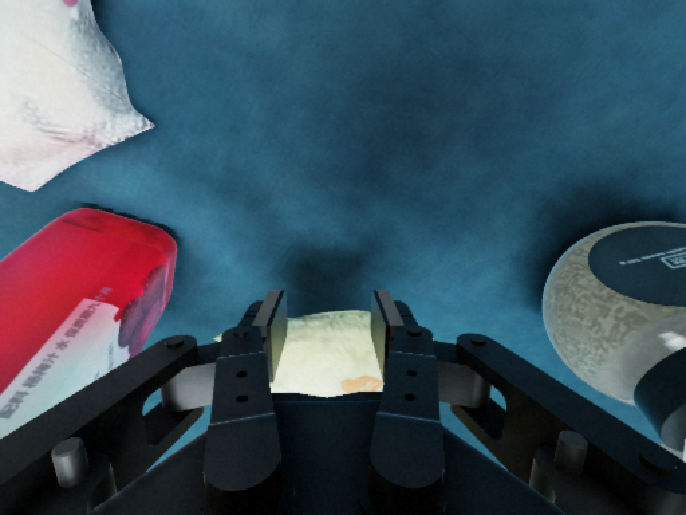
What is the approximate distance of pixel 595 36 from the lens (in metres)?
0.15

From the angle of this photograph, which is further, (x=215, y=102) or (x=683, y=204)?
(x=683, y=204)

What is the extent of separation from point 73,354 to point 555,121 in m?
0.23

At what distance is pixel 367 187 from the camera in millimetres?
190

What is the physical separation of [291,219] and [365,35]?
3.79 inches

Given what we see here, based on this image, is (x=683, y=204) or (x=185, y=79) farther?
(x=683, y=204)

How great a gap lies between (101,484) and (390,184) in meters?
0.16

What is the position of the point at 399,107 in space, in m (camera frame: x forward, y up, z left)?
(0.167, 0.070, -0.027)

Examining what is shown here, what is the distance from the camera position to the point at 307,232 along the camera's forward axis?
207 millimetres

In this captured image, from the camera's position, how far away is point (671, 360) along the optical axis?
0.476ft

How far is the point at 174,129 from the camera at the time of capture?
0.17 metres

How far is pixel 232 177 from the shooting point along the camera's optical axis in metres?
0.19

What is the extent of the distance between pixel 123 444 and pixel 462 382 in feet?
0.30

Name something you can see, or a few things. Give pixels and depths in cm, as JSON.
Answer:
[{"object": "spice jar", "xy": [610, 317], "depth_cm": 16.1}]

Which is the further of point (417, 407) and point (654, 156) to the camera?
point (654, 156)

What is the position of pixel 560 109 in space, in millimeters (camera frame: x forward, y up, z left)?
(167, 69, -102)

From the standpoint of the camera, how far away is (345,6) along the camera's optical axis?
0.14 metres

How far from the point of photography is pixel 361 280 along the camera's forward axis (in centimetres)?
22.8
